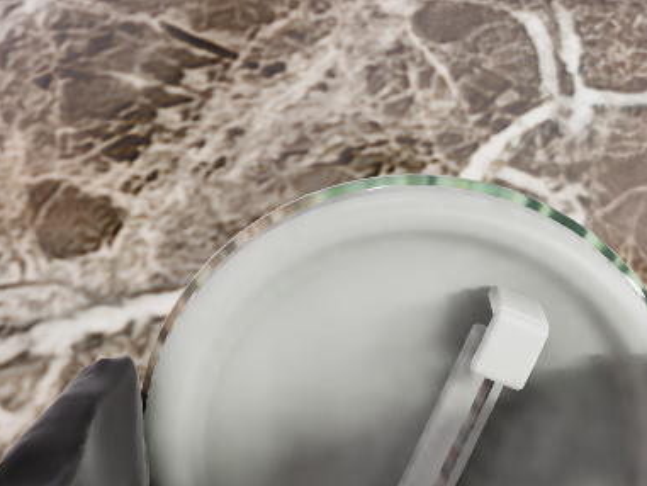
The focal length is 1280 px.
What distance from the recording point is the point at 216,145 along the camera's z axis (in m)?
0.250

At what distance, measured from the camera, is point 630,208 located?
274 mm

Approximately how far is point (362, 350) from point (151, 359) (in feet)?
0.053

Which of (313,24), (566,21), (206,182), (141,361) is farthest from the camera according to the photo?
(566,21)

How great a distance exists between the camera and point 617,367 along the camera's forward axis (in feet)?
0.321

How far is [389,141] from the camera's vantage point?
0.263m

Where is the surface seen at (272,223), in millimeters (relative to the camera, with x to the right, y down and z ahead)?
(-4, -1, 96)

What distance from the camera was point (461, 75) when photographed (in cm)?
27.7

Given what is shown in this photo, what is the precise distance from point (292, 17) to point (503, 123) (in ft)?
0.164

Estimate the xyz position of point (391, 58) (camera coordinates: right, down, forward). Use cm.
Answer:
(1.4, -3.9, 27.3)

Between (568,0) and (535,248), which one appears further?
(568,0)

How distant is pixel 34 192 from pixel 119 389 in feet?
0.489

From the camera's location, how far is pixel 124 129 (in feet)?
0.806

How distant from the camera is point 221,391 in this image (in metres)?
0.100

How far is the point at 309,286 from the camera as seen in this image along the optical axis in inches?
3.83

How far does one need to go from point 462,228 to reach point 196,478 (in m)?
0.029

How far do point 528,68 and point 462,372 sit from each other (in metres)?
0.195

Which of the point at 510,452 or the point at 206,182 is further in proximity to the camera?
the point at 206,182

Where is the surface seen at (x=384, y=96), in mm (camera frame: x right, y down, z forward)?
(13, -31, 268)

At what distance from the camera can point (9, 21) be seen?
0.818 feet

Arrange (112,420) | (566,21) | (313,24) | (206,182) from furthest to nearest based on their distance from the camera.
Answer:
(566,21) → (313,24) → (206,182) → (112,420)

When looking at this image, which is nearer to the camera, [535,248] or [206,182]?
[535,248]
